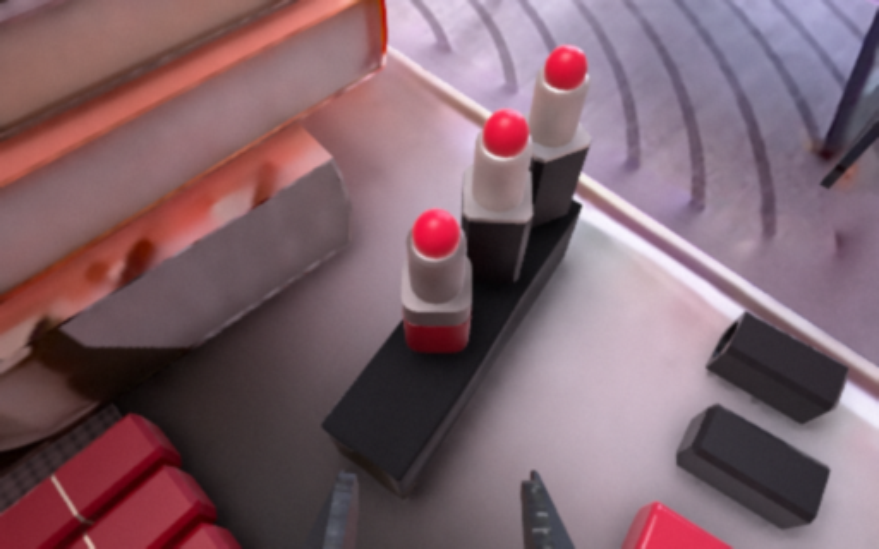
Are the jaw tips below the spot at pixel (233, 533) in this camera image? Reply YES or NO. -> NO
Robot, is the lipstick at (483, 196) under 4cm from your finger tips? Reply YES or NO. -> NO
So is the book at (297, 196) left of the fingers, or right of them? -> Left
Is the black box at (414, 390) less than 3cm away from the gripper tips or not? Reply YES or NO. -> NO
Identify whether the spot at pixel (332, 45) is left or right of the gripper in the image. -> Left
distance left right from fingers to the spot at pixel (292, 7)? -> Left 5cm
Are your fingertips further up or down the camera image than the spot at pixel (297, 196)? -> Down
